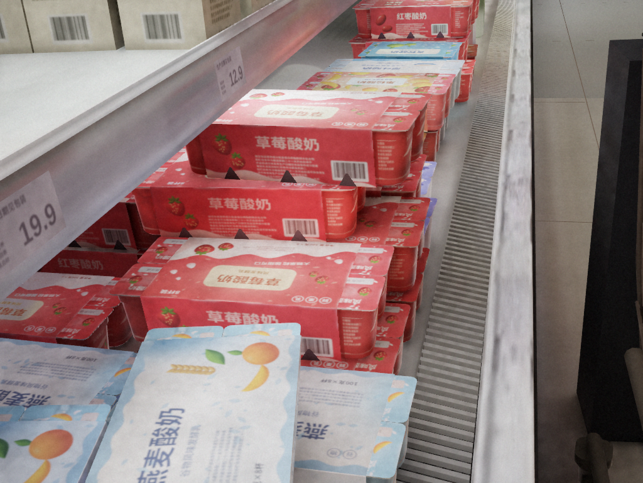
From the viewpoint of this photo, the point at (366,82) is 4.3 feet away.
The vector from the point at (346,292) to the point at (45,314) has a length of 1.1 feet.
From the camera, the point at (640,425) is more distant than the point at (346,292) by 2.1 feet.
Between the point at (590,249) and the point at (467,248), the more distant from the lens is the point at (590,249).
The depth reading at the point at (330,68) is 4.7 feet.
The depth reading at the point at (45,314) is 2.7 feet.
